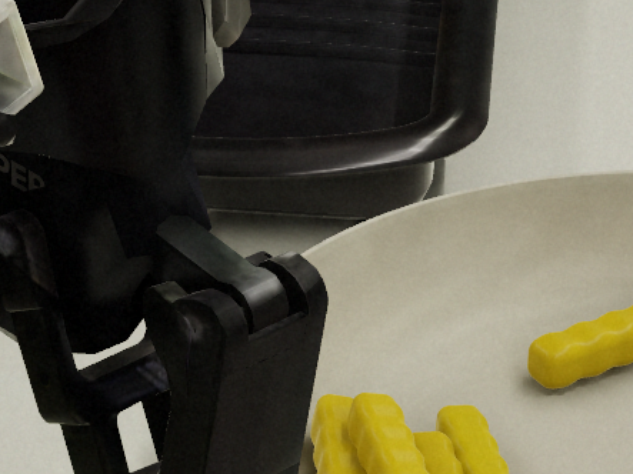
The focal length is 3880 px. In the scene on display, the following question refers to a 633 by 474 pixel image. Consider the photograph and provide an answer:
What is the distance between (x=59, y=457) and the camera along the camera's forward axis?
970 millimetres

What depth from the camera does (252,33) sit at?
1.18m

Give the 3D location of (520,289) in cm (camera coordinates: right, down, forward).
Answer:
(5.4, 1.4, 102.7)

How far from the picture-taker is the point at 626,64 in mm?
1173

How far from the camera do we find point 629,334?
3.285 feet

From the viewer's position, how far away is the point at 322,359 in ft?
3.24

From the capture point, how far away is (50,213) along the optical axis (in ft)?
2.40

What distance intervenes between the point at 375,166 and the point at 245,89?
0.344 feet

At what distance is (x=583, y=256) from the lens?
40.67 inches

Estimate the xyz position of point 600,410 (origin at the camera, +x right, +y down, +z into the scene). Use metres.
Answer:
(0.073, 0.044, 0.990)

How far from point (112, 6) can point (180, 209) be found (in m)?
0.06

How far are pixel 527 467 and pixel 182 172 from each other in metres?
0.26

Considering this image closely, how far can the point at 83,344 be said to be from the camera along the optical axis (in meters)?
0.74
